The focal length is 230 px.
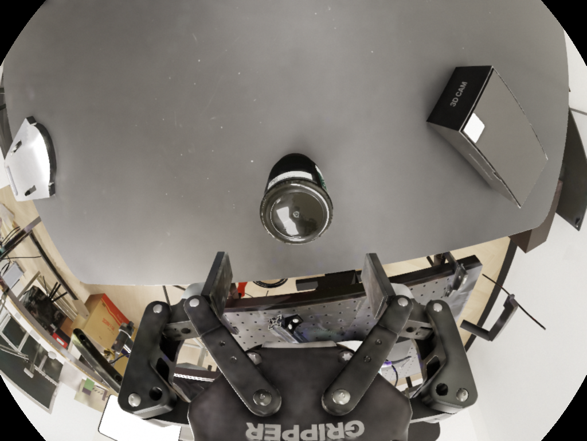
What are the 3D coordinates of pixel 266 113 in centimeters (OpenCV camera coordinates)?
(-3.3, -12.9, 25.5)

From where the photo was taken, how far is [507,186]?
0.216 metres

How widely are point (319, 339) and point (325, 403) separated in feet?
1.594

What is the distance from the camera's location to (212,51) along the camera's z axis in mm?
211

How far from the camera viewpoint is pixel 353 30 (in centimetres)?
19.9

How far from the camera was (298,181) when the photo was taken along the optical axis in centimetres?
17.9

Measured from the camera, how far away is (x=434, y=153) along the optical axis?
275 millimetres

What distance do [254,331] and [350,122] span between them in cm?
45.6

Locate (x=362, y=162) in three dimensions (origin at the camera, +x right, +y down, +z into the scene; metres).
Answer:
(0.090, -0.076, 0.286)

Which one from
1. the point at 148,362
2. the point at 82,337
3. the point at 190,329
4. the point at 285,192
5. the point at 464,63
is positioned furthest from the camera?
the point at 82,337

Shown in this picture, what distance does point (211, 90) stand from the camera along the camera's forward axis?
0.777 ft

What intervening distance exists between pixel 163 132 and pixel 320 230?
0.245 meters

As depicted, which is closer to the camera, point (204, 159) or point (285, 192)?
point (285, 192)

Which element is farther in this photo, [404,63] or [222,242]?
[222,242]

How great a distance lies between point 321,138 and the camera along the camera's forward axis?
0.271m

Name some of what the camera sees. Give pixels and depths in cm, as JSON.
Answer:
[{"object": "bottle", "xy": [282, 204], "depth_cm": 18.9}, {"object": "slotted plate", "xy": [41, 175], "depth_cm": 25.1}, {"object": "black box", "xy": [457, 93], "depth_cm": 19.9}]

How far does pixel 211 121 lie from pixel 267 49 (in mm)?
113

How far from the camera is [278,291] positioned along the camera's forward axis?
4.777 ft
